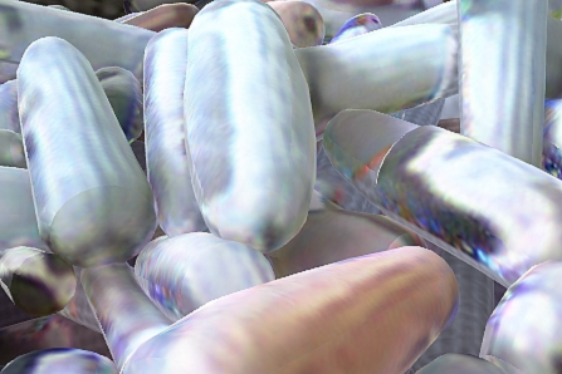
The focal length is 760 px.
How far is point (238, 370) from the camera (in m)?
0.15
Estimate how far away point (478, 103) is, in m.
0.33
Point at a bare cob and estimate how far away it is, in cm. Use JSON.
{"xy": [234, 89], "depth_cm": 28.4}
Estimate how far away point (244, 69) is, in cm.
29.7
